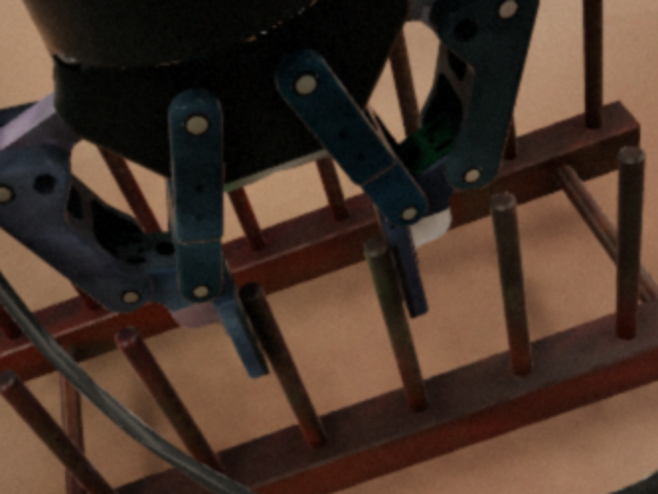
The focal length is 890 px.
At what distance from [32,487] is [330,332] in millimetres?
154

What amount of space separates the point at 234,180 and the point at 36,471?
0.243 meters

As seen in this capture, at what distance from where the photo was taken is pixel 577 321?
0.403 meters

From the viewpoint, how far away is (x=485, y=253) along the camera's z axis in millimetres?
438

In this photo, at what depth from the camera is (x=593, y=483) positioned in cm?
35.2

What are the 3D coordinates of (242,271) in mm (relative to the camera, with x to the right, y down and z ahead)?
(-38, 11, 390)

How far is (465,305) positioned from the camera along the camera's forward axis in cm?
42.0

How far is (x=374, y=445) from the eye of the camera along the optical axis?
12.49 inches

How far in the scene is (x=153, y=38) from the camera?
0.161 m

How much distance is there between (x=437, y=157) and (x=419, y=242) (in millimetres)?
29

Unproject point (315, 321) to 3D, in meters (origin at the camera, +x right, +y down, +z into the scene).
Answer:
(-0.007, 0.036, 0.429)

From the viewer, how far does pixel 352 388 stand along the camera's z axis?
1.313ft

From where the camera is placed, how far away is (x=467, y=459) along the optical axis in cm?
36.8

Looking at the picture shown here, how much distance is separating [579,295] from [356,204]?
11.0 cm

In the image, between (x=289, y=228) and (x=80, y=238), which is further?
(x=289, y=228)

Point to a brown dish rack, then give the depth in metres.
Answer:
(362, 447), 0.317 metres

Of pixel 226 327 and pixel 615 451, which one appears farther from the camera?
pixel 615 451

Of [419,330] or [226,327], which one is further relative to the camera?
[419,330]
